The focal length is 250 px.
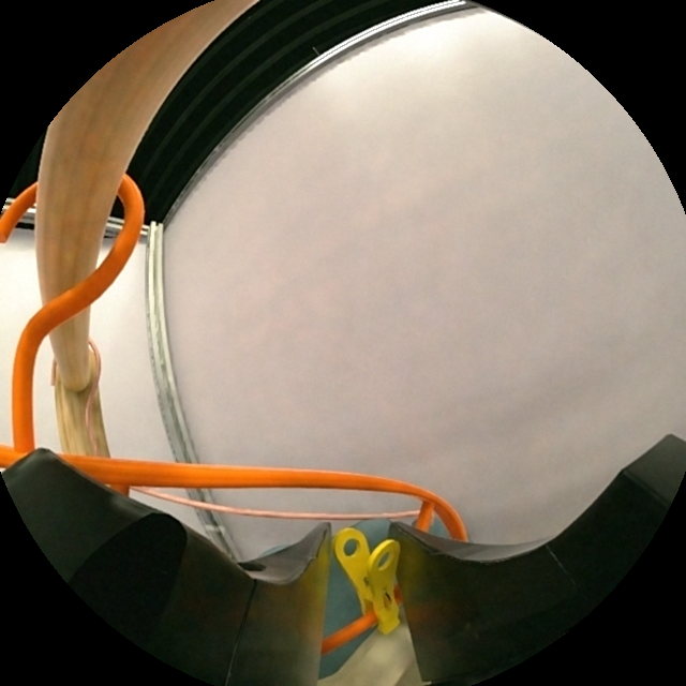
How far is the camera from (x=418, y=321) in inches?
6.90

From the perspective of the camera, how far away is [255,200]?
0.265 meters

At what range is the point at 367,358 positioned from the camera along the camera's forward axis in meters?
0.195

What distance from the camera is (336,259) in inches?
8.21

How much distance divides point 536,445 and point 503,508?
0.189 ft

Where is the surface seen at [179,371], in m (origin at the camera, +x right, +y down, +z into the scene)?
(-0.270, 0.047, 0.356)

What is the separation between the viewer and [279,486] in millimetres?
62

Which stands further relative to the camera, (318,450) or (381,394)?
(318,450)

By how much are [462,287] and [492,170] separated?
0.339ft

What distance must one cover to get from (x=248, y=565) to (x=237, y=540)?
0.419 m

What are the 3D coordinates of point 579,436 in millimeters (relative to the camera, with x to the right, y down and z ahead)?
(167, 66, 113)

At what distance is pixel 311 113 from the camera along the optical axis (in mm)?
227

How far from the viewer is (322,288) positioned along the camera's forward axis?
8.48 inches

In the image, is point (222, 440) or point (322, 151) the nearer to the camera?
point (322, 151)

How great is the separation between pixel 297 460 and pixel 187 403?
0.236 metres

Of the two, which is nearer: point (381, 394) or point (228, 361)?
point (381, 394)

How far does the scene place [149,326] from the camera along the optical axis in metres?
0.345
